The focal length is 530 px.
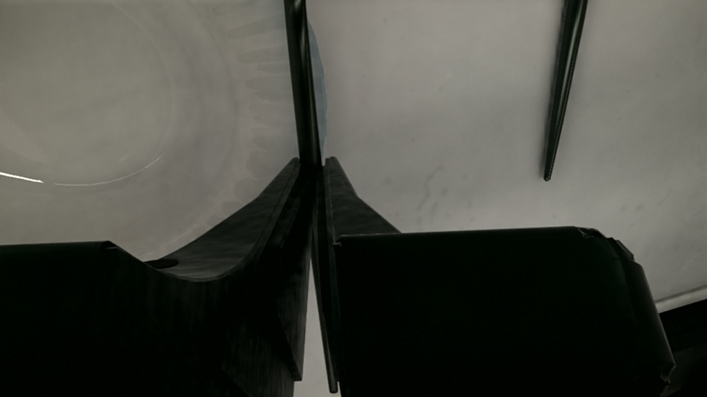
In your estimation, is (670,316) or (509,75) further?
(670,316)

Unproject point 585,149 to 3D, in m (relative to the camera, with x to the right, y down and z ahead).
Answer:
(0.107, -0.023, 0.247)

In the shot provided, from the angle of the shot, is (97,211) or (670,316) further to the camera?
(670,316)

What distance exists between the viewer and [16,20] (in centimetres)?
17.6

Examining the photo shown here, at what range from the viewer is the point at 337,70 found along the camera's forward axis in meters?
0.21

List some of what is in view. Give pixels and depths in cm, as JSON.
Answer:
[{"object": "dark thin utensil", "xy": [573, 9], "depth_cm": 20.3}]

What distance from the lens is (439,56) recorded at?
21.1 centimetres

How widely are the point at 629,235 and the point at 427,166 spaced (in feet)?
0.41

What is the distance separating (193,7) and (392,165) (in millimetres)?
108

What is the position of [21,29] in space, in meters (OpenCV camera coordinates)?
(-0.110, -0.056, 0.178)

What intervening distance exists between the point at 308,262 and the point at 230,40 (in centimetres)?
7.7

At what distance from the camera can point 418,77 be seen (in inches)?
8.44

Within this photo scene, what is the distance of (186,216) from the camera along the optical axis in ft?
0.67

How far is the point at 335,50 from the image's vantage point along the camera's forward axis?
8.00 inches

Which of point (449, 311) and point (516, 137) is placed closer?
point (449, 311)

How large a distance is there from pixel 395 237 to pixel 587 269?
1.2 cm

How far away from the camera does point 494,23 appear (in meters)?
0.21

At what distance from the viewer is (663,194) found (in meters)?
0.27
